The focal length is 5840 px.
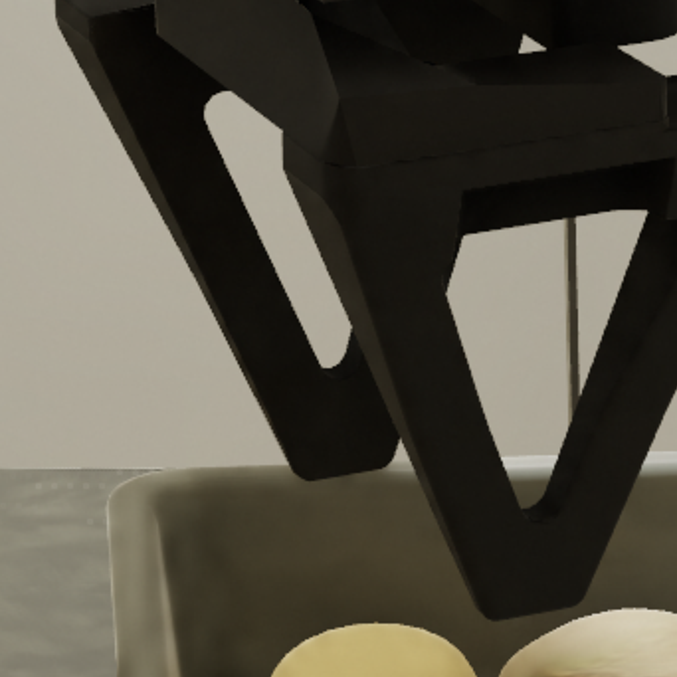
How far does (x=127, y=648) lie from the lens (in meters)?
0.889

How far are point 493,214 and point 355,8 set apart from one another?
0.108 ft

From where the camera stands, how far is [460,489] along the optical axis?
0.772 meters

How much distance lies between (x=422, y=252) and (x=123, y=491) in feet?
0.698

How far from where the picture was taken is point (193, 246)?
0.823m

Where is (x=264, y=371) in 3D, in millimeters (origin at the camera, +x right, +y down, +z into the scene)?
(-11, 5, 832)

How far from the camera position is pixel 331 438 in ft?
2.752

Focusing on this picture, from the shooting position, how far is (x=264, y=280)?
0.828 meters

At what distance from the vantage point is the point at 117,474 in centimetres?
106.5

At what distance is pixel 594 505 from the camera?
2.564 ft

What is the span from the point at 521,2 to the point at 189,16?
0.045 metres

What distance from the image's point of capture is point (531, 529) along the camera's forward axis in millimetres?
780

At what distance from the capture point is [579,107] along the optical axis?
2.438 feet

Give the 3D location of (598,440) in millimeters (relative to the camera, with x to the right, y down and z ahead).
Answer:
(35, 14, 776)

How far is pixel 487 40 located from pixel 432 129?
97 mm

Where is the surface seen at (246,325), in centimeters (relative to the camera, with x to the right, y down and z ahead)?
(-1.3, -0.2, 82.9)
